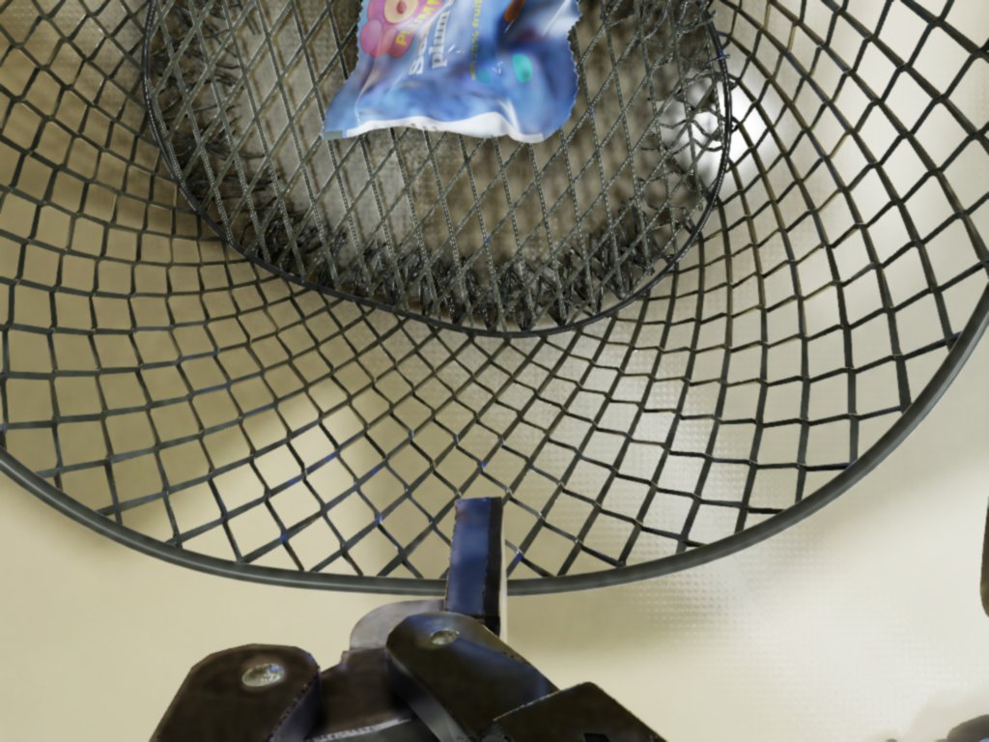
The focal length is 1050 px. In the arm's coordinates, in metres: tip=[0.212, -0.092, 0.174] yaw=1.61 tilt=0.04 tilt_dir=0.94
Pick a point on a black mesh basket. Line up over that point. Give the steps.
Black mesh basket: pixel (42, 490)
Where the gripper would land: (646, 350)
Error right in the picture ≈ -0.118 m
Error up in the picture ≈ 0.004 m
Picture right, in the arm's axes = (cos(yaw), sin(yaw)) = (cos(1.61), sin(1.61)) = (-0.039, 0.999)
Picture up, in the arm's axes = (-sin(yaw), cos(yaw)) = (-0.999, -0.039)
Move = error right × picture right + error up × picture up = -0.118 × (-0.039, 0.999) + 0.004 × (-0.999, -0.039) = (0.001, -0.118) m
Target = tip + move = (0.212, -0.092) + (0.001, -0.118) = (0.213, -0.210) m
Distance to move = √(0.001² + (-0.118)²) = 0.118 m
Lined up before moving (within 0.02 m)? 0.118 ≥ 0.02, so no
